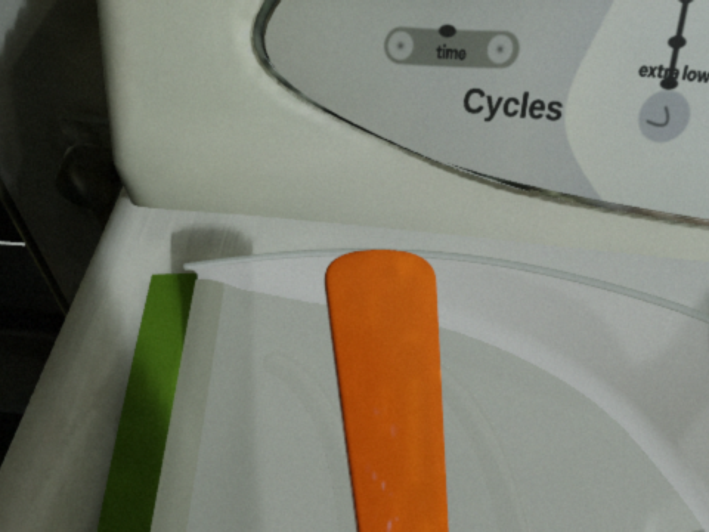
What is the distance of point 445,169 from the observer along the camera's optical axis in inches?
10.92

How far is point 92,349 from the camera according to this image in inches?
10.93

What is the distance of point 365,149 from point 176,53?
0.212 feet

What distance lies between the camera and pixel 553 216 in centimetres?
28.4

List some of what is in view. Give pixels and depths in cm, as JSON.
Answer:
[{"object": "orange spoon", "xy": [399, 305], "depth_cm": 17.5}]

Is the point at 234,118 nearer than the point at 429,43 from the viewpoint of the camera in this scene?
No

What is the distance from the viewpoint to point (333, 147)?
27.6cm

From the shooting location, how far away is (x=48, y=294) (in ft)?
4.375

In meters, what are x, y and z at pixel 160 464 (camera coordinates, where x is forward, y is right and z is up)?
(0.251, -0.055, -0.056)

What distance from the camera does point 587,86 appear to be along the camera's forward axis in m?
0.250

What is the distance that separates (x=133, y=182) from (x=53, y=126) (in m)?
0.532

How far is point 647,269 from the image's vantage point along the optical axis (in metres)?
0.285

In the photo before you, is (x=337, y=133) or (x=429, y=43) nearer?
(x=429, y=43)

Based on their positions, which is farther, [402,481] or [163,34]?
[163,34]

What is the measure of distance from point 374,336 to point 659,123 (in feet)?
0.419

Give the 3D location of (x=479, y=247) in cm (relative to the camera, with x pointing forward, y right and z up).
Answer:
(29.3, 4.2, 0.6)

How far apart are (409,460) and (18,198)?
2.620 feet

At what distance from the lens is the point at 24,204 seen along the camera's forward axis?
88.4cm
